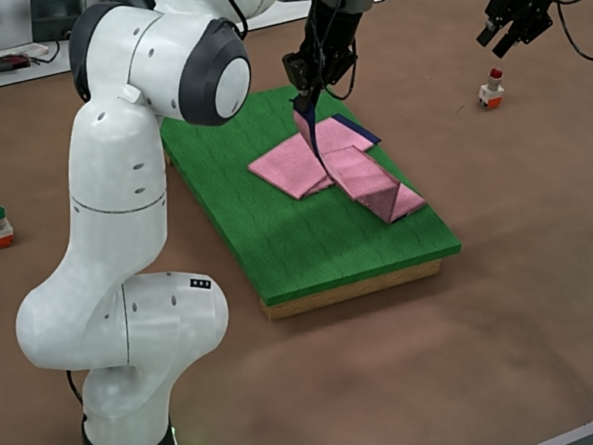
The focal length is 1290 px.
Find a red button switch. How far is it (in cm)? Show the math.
Location: (494, 96)
Endpoints: (488, 108), (496, 68)
Span in pixels = sqrt((496 - 488)**2 + (108 - 68)**2) = 41 px
Actual span ~ 8.2 cm
Distance = focal length * actual span / span in pixels = 1290 * 8.2 / 41 = 258.0 cm
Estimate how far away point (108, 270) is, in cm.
147.0
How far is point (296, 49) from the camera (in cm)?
270.1
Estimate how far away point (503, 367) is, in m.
2.051
